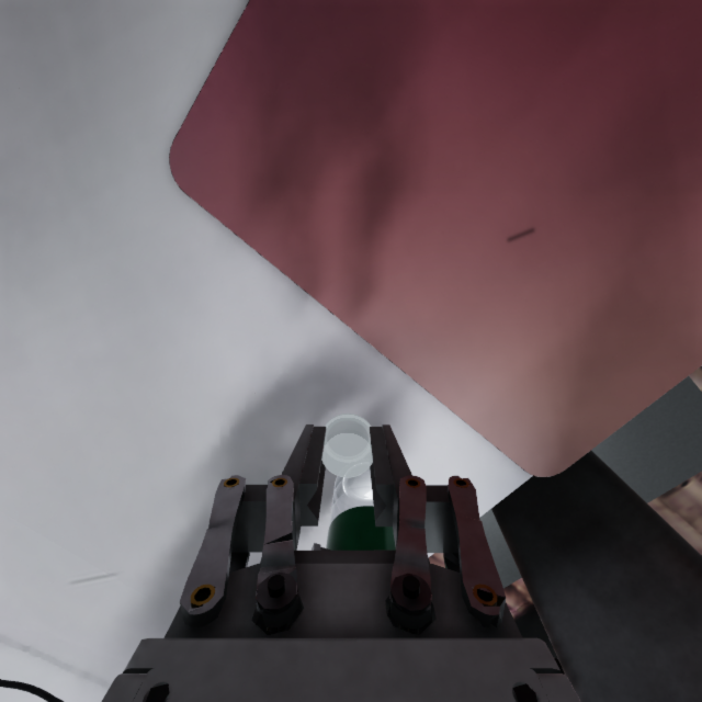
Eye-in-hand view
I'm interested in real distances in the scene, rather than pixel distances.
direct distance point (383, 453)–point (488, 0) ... 264 mm
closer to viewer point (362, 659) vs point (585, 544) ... point (362, 659)
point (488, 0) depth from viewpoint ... 193 mm
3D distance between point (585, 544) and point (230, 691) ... 365 mm
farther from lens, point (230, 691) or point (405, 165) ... point (405, 165)
